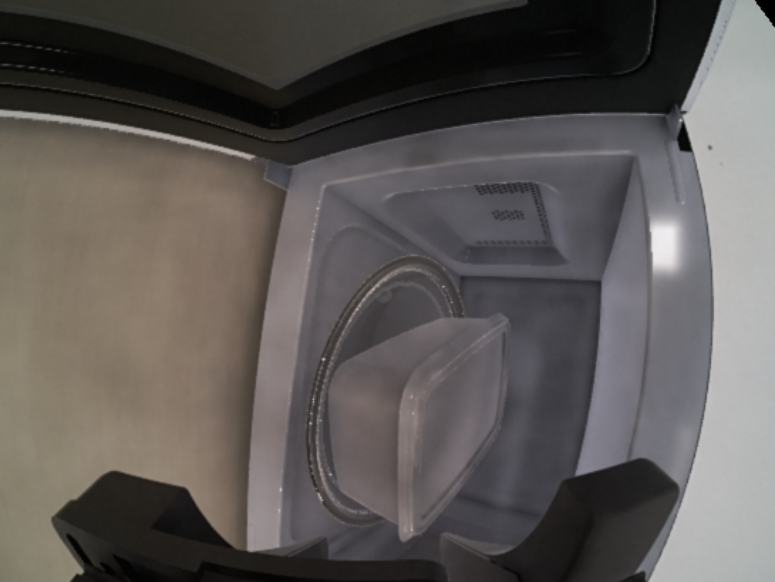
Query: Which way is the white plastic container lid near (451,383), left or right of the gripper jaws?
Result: right
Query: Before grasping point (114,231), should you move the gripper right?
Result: no
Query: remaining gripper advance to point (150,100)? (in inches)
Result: about 0.4 in
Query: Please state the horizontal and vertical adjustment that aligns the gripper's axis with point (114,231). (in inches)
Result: 5.7 in to the left, then 5.6 in up
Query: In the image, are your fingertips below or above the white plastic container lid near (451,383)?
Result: below
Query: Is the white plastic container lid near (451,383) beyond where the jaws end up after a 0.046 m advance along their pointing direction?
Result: yes
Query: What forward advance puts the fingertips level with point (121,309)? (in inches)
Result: about 1.5 in
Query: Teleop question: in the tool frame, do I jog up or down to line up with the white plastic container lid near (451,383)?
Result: up
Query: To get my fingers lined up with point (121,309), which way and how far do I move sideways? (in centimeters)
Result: 14.3 cm to the left
